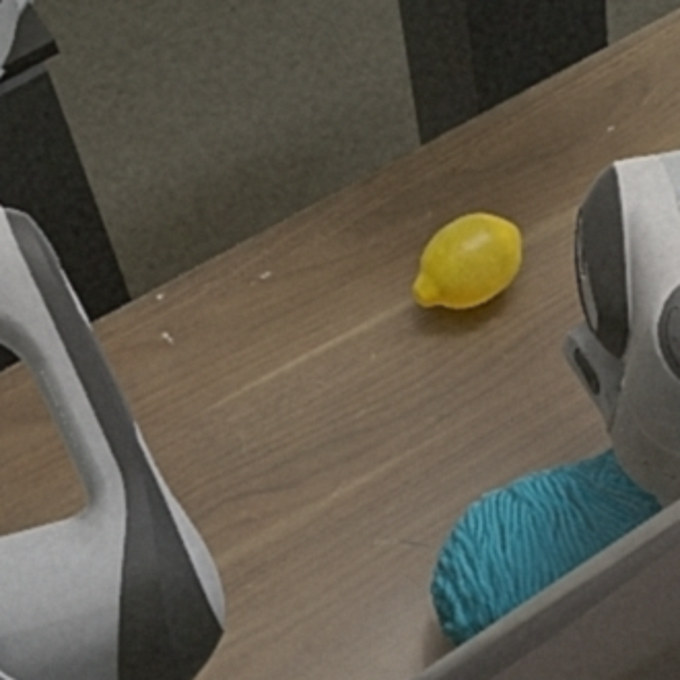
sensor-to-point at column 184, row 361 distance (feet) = 5.9
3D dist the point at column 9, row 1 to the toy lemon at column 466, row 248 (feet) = 1.4
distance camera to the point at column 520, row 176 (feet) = 6.0
